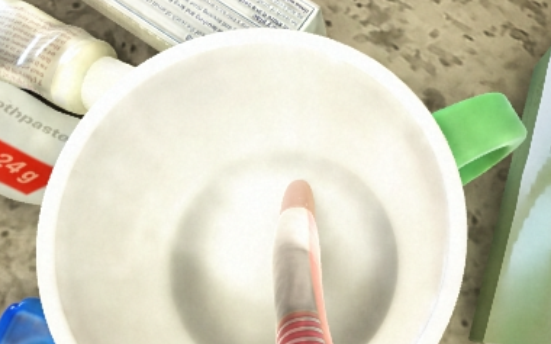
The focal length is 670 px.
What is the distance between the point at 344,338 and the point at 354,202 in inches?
1.52

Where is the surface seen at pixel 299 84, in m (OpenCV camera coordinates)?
(0.005, -0.019, 0.148)

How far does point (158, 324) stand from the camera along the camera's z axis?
6.74 inches

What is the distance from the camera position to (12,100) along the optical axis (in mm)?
201

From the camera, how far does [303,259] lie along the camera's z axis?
148 mm

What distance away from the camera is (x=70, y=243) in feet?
0.43

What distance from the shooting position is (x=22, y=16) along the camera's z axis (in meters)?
0.22

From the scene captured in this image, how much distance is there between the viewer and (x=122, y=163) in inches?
5.78

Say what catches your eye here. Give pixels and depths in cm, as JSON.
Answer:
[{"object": "toothpaste tube", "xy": [15, 124], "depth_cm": 20.1}]

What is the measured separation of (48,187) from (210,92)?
40 millimetres

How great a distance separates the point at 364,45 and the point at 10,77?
4.31 inches

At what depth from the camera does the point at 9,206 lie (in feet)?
0.72

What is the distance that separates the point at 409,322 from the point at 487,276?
0.219 feet

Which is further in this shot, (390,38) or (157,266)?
(390,38)

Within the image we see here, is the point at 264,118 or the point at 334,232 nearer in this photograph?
the point at 264,118

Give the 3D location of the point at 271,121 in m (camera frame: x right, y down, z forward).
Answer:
(-0.001, -0.013, 0.174)

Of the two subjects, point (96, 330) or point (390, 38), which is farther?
point (390, 38)

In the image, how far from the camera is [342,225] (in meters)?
0.20
